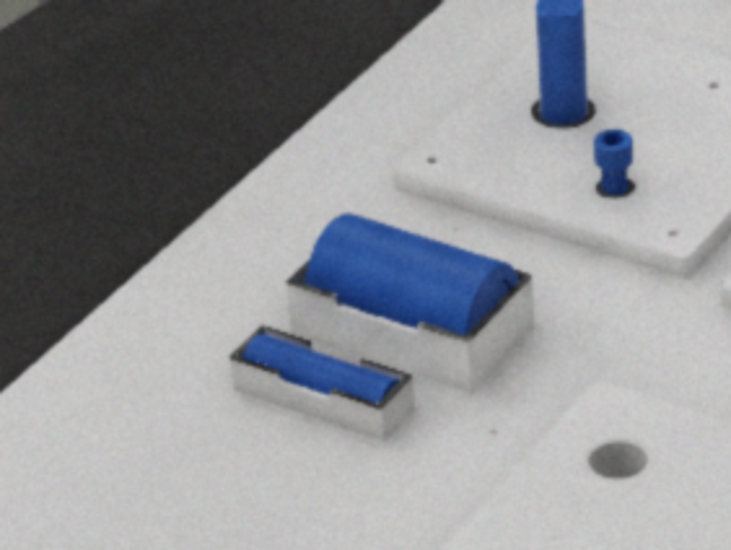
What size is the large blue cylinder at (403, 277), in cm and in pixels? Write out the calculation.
Actual size ≈ 5.9 cm
Opposite edges: (313, 248), (493, 306)
Size in pixels = √((493 - 313)² + (306 - 248)²) = 189 px
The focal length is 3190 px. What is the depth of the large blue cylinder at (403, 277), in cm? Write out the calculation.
Distance = focal length × actual size / size in pixels = 3190 × 5.9 / 189 = 99.6 cm
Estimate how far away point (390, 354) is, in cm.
97.7
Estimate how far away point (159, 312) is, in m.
1.005
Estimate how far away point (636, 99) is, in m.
1.075
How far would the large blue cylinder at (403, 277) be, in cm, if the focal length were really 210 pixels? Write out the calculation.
Distance = focal length × actual size / size in pixels = 210 × 5.9 / 189 = 6.6 cm
